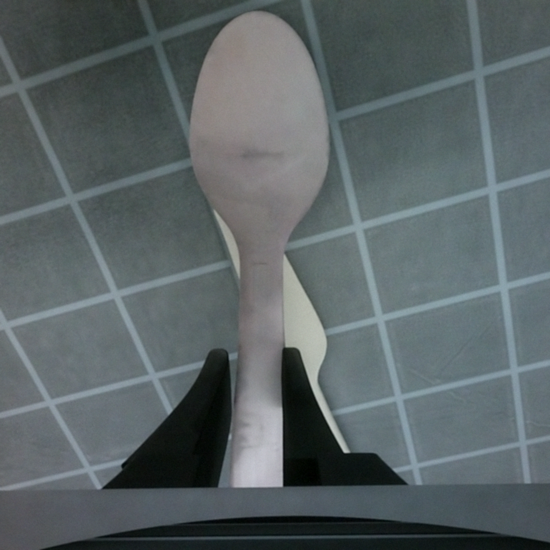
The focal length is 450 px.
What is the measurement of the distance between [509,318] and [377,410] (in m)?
0.065

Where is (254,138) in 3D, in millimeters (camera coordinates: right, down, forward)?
(-5, -31, 102)

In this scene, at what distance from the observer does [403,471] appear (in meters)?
0.205

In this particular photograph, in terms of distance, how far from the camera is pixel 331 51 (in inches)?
5.58

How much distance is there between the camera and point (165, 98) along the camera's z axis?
0.484 ft

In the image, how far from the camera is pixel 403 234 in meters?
0.164

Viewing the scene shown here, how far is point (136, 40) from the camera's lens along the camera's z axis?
14.2 centimetres

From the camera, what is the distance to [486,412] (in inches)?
7.56

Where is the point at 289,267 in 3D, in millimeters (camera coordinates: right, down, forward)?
(5, -3, 166)

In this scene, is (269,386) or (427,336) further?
(427,336)

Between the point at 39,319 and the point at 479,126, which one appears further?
the point at 39,319

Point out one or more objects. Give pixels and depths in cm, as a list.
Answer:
- pink spoon (280, 109): 10.2 cm

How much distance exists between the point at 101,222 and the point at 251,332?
0.246 feet

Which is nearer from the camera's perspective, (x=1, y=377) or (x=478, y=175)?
(x=478, y=175)

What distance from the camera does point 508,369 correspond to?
18.4cm

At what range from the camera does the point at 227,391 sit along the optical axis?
12.5cm

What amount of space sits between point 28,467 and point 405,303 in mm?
182

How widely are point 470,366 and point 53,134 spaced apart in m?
0.178
